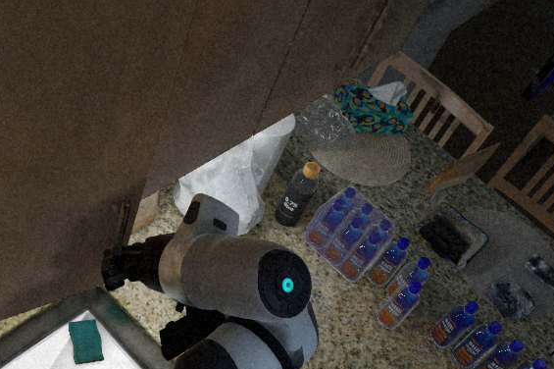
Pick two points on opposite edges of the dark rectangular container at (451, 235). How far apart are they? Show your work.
Actual size ≈ 17.1 cm
Opposite edges: (427, 214), (475, 256)
Size in the image = √((475 − 427)² + (256 − 214)²) = 64 px
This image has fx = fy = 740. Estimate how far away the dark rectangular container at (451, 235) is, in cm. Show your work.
Depth = focal length × actual size ÷ size in the image = 740 × 17.1 ÷ 64 = 197.7 cm
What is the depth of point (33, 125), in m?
0.77
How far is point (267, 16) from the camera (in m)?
1.12
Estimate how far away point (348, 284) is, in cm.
204.4
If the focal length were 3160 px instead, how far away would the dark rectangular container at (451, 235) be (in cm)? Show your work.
Depth = focal length × actual size ÷ size in the image = 3160 × 17.1 ÷ 64 = 844.3 cm
